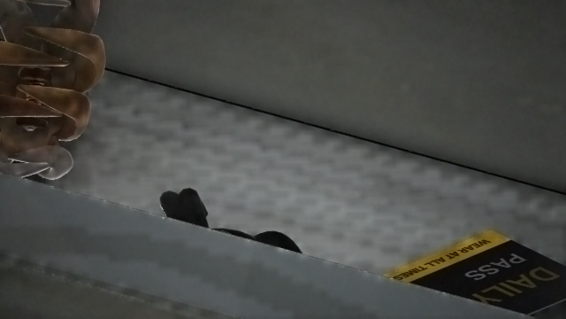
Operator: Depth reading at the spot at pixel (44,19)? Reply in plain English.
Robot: Relative to the camera, the spot at pixel (44,19) sits at a depth of 66.9 cm.
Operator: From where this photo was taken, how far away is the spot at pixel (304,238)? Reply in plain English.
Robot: The spot at pixel (304,238) is at a depth of 62.9 cm.
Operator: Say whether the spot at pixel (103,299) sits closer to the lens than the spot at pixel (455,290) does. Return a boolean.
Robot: True
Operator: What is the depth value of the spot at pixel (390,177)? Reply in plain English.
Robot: The spot at pixel (390,177) has a depth from the camera of 66.3 cm.
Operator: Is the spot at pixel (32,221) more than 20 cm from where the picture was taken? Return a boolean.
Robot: True
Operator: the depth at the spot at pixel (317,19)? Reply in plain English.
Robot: From the lens, the spot at pixel (317,19) is about 65.6 cm away.
